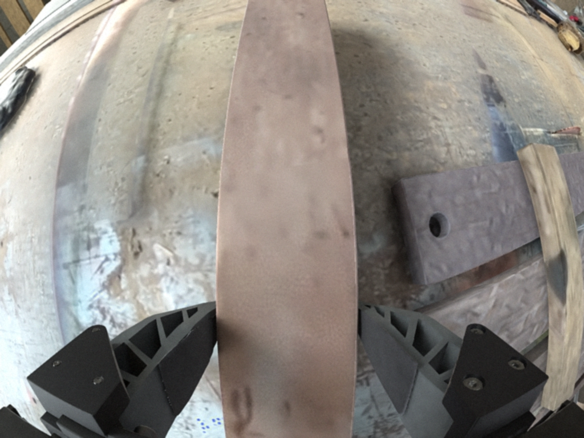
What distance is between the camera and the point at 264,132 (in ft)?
0.365

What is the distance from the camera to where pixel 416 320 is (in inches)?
3.09

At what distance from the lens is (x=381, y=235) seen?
16.1 centimetres

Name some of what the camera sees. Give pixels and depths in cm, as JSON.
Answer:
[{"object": "grey plank", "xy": [463, 224], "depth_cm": 14.3}, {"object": "wooden slat", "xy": [550, 222], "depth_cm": 12.8}, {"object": "long tan moulding", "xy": [98, 8], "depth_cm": 21.8}]

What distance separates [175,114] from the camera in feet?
0.584

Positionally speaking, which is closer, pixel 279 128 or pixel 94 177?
pixel 279 128

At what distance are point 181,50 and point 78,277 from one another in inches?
8.99

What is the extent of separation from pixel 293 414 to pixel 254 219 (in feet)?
0.285

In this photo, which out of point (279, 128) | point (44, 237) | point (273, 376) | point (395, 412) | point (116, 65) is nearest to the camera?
point (273, 376)

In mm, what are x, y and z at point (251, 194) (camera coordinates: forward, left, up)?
(105, 17, 10)

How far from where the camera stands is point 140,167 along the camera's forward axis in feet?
0.556

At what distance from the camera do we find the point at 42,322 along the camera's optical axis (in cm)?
14.3

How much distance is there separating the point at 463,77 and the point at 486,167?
11.8 cm

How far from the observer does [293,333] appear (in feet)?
0.308

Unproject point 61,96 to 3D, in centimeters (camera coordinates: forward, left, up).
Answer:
(18.9, 28.0, 14.9)

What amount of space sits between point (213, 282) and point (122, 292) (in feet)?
0.247

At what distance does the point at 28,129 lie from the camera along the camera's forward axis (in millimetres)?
182

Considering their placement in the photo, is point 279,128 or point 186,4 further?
point 186,4
